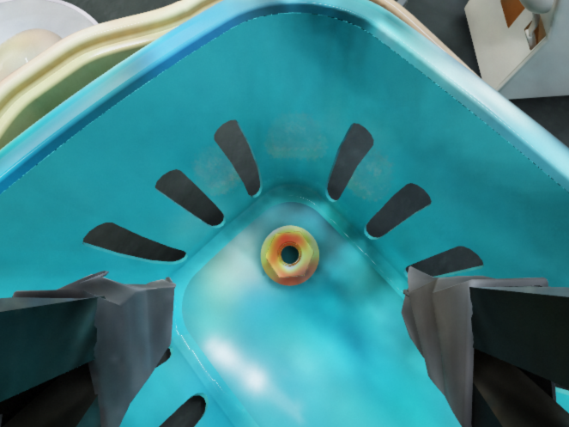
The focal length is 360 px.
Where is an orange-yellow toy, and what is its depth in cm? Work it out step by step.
Pixel: (275, 247)
Edge pixels: (290, 225), (290, 286)
Apparent size = 286 - 225 = 61 px
Physical size ~ 3.5 cm
Depth = focal length * physical size / apparent size = 360 * 3.5 / 61 = 20.7 cm
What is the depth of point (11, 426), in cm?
5.1
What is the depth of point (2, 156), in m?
0.094
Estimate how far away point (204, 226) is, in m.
0.193
